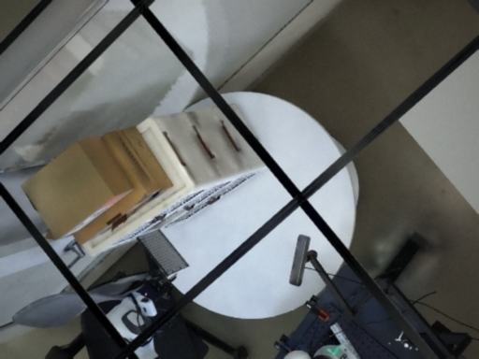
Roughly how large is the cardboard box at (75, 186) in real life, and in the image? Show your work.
Actual span ~ 30.4 cm
Edges: (39, 214), (114, 158)
Span in pixels = sqrt((114 - 39)**2 + (214 - 158)**2) = 94 px
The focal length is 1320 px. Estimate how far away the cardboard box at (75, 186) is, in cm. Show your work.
Depth = focal length * actual span / span in pixels = 1320 * 30.4 / 94 = 426.9 cm
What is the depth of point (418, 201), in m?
5.755
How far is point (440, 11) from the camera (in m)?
5.634
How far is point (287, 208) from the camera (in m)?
3.130
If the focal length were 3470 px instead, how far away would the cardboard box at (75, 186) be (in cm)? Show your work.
Depth = focal length * actual span / span in pixels = 3470 * 30.4 / 94 = 1122.2 cm
